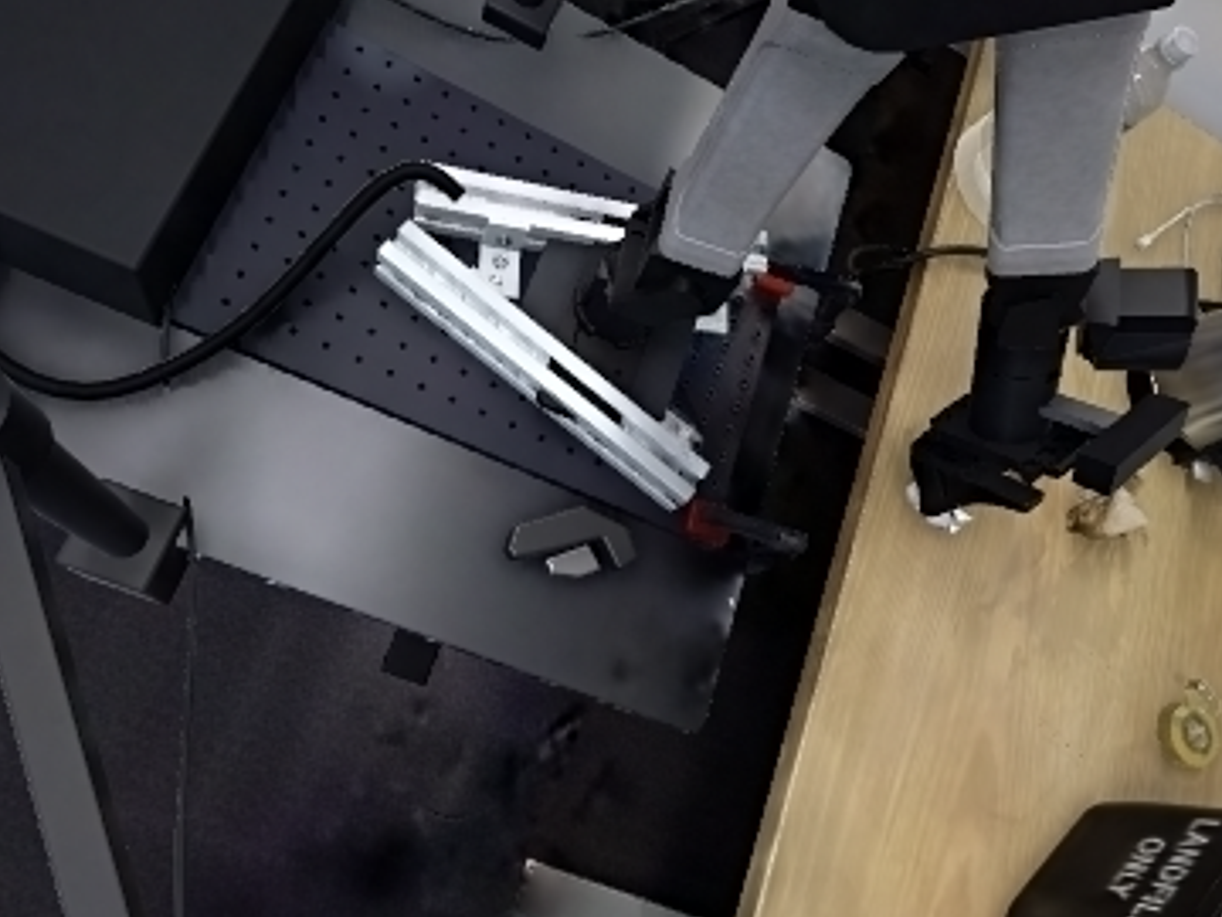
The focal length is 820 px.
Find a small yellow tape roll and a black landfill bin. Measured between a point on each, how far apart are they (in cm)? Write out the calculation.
Small yellow tape roll: at (1199, 704), depth ≈ 76.4 cm
Black landfill bin: at (1152, 905), depth ≈ 56.2 cm
Gap in the image plane ≈ 20.4 cm
Depth gap = 76.4 - 56.2 = 20.2 cm
Total distance = sqrt(gap in the image plane^2 + depth gap^2) = sqrt(20.4^2 + 20.2^2) = 28.7 cm
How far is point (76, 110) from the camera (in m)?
0.524
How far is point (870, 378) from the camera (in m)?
1.687
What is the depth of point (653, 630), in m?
0.668
